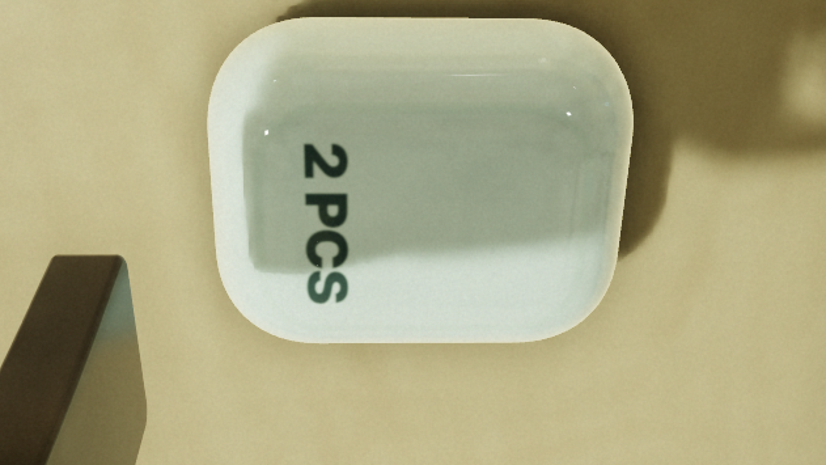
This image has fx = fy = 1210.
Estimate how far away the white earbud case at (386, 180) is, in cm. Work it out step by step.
Actual size ~ 5.1 cm
Opposite edges: (211, 180), (627, 180)
Apparent size = 627 - 211 = 416 px
Distance = focal length * actual size / apparent size = 1210 * 5.1 / 416 = 14.8 cm
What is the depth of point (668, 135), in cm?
16.7
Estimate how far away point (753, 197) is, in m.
0.172
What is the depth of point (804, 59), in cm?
16.2
